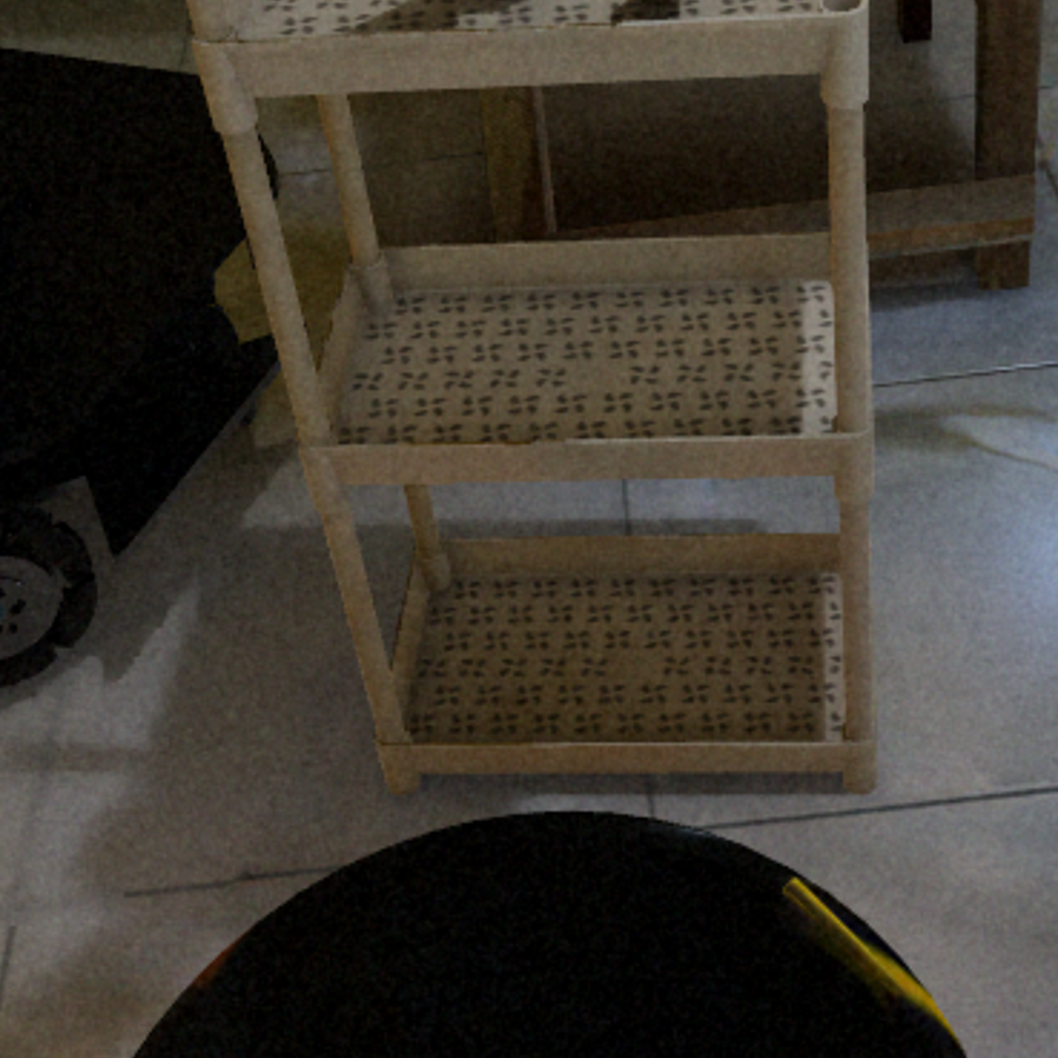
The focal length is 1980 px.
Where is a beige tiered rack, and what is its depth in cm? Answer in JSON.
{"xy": [626, 331], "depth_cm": 120.4}
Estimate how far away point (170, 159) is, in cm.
144.7
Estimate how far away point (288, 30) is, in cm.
100.2
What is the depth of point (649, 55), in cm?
92.5
